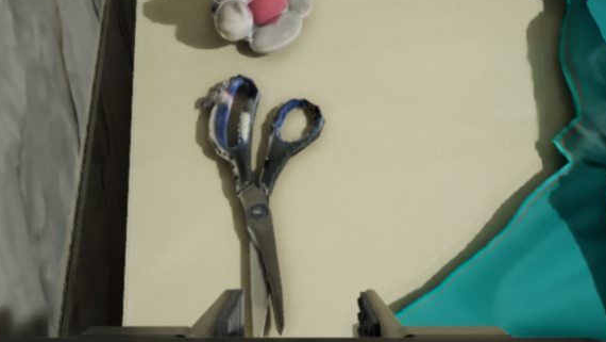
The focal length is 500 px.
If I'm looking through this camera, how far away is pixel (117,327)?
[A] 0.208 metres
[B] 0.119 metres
B
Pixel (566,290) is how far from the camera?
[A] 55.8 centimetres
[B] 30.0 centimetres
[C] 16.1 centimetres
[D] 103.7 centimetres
B
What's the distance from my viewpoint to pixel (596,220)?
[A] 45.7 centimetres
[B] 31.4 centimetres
B
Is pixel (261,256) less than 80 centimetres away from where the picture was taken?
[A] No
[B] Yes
B
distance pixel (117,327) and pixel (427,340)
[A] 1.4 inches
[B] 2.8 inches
B
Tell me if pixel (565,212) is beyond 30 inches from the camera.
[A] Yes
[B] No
B
